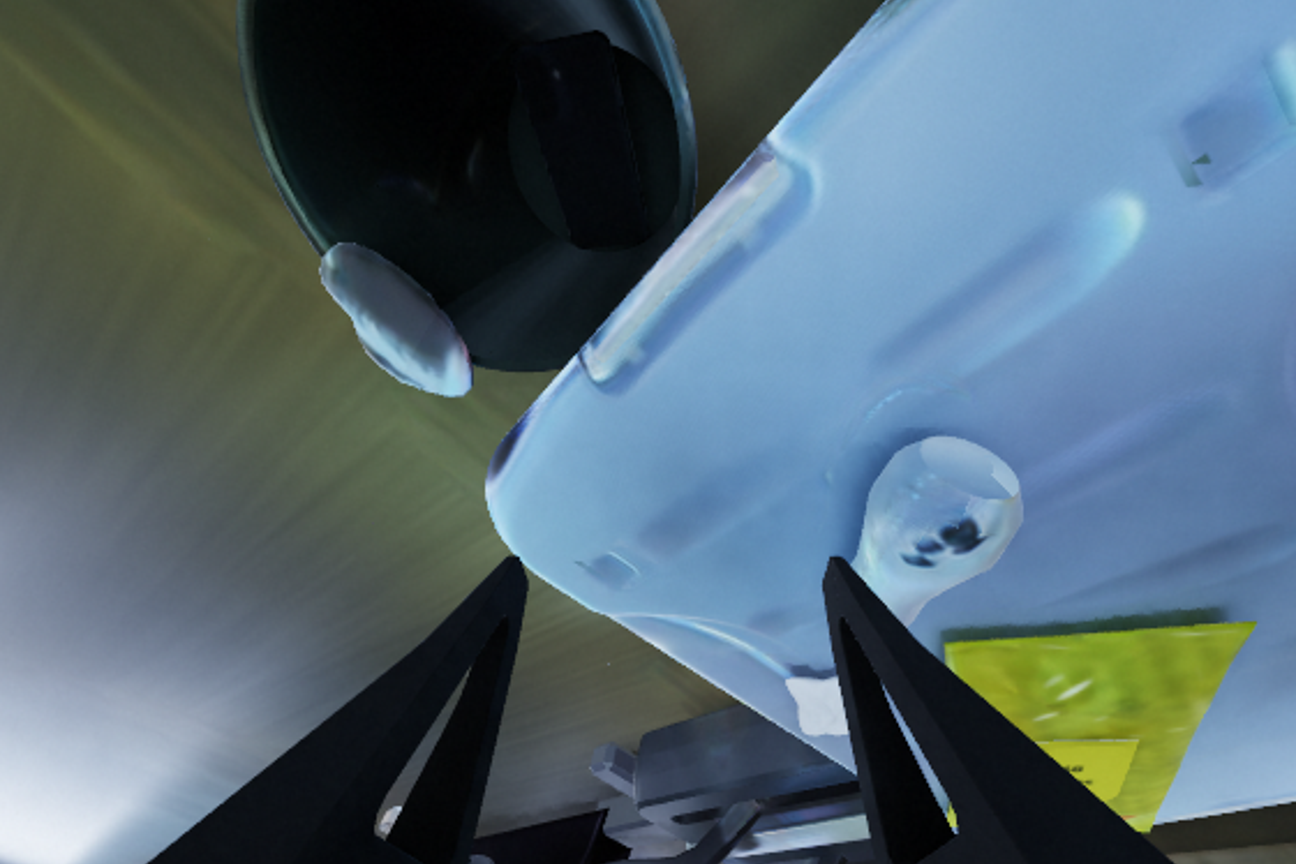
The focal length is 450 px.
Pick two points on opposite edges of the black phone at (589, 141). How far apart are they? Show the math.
True span ≈ 8.8 cm
Endpoints: (541, 152), (630, 133)
Apparent span = sqrt((630 - 541)^2 + (152 - 133)^2) = 91 px
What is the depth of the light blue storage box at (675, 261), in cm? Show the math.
True span ≈ 10.6 cm
Endpoints: (591, 354), (773, 156)
Apparent span = sqrt((773 - 591)^2 + (354 - 156)^2) = 269 px
Depth = focal length * true span / apparent span = 450 * 10.6 / 269 = 17.7 cm
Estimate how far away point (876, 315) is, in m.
0.18
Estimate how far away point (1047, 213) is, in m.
0.15
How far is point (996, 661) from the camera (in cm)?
26.3
